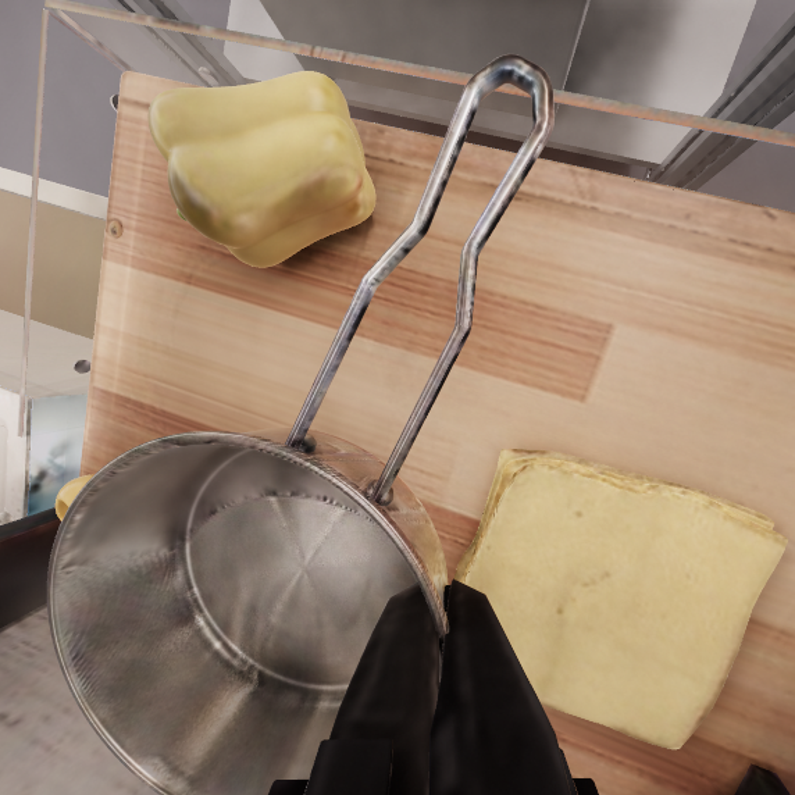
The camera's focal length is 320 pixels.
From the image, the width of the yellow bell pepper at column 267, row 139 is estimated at 5.7cm.
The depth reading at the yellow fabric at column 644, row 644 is 12.6cm.
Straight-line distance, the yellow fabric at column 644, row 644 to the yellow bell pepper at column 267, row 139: 21.6cm.
